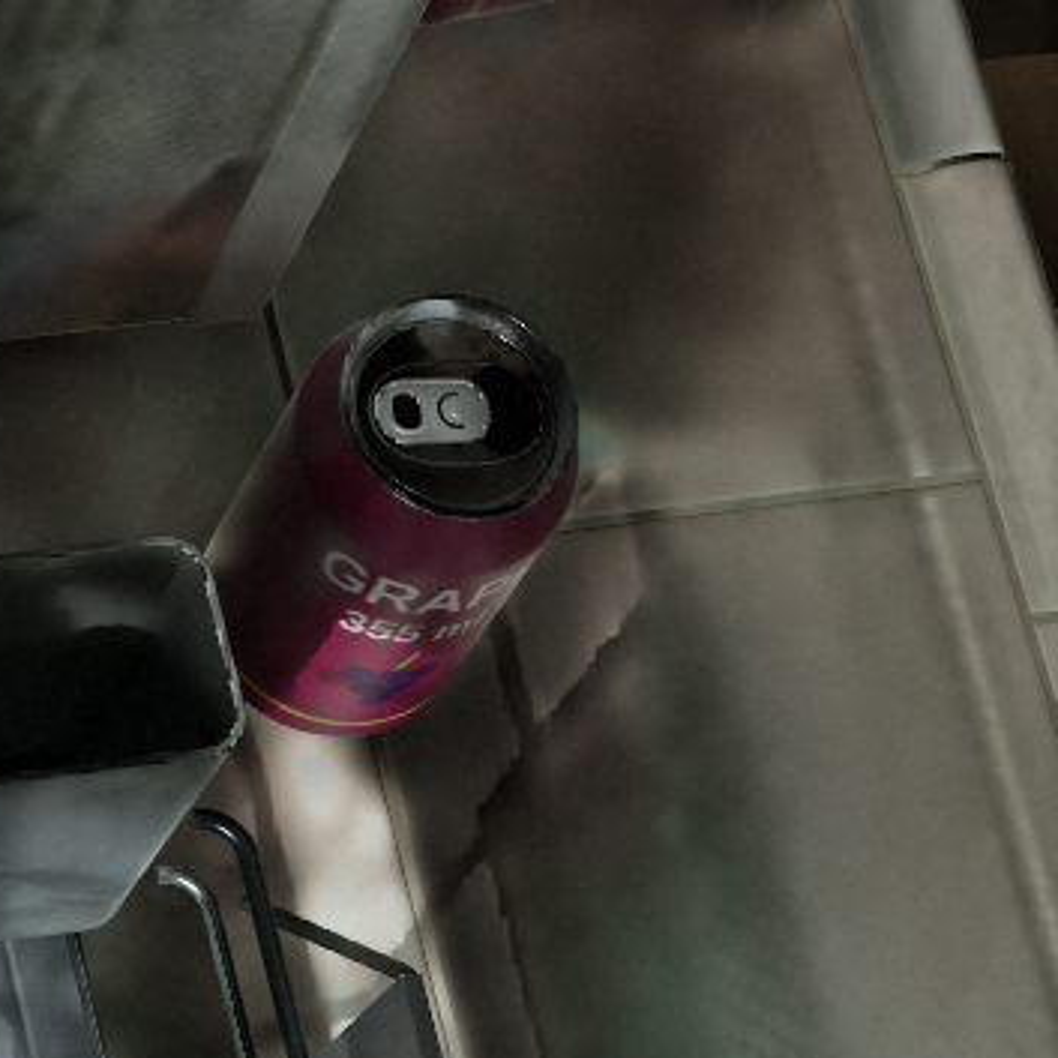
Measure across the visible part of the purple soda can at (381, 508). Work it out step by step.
Physical size ≈ 6.4 cm
Edge pixels: (270, 434), (509, 594)
Size in the image = √((509 − 270)² + (594 − 434)²) = 288 px
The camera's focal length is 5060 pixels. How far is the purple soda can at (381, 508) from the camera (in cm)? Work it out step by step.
Depth = focal length × physical size / size in the image = 5060 × 6.4 / 288 = 112.4 cm
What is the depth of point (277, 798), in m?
1.203
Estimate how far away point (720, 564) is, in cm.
124.7
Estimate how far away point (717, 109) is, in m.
1.295
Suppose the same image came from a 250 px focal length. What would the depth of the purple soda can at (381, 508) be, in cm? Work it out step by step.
Depth = focal length × physical size / size in the image = 250 × 6.4 / 288 = 5.6 cm
